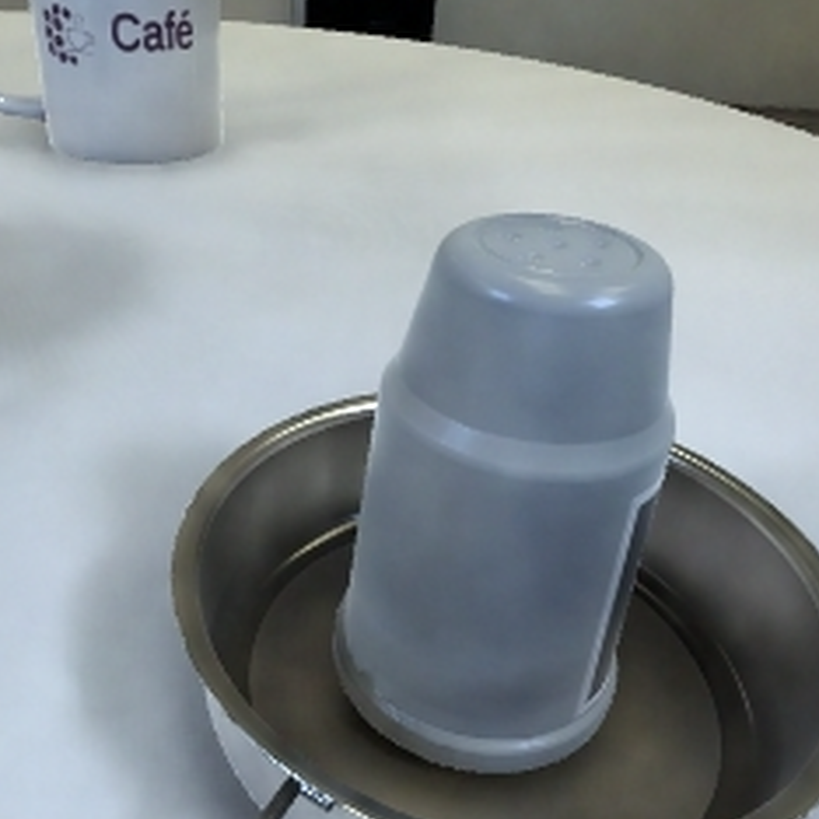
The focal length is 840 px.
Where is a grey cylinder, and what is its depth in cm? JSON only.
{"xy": [565, 414], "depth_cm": 9.3}
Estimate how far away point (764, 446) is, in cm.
20.4
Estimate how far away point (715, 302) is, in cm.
27.4
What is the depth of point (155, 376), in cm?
21.8
